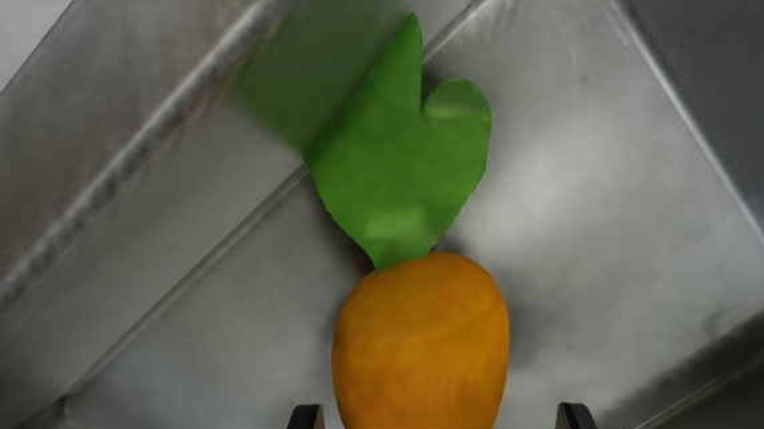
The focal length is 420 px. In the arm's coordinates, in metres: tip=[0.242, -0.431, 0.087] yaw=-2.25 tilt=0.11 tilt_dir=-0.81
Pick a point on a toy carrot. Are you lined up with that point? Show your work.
Toy carrot: pixel (377, 185)
Spot straight below the gripper: (433, 364)
Offset right in the picture ≈ -0.016 m
Offset up in the picture ≈ 0.061 m
Picture right, in the arm's axes = (cos(yaw), sin(yaw)) = (cos(-2.25), sin(-2.25)) = (-0.628, -0.778)
Picture up, in the arm's axes = (-sin(yaw), cos(yaw)) = (0.778, -0.628)
Move = offset right * picture right + offset up * picture up = -0.016 * (-0.628, -0.778) + 0.061 * (0.778, -0.628) = (0.058, -0.026) m
New position = tip + move = (0.242, -0.431) + (0.058, -0.026) = (0.300, -0.457) m
Distance to move = sqrt(0.058^2 + (-0.026)^2) = 0.064 m
Lined up (within 0.02 m)? 0.064 >= 0.02, so no
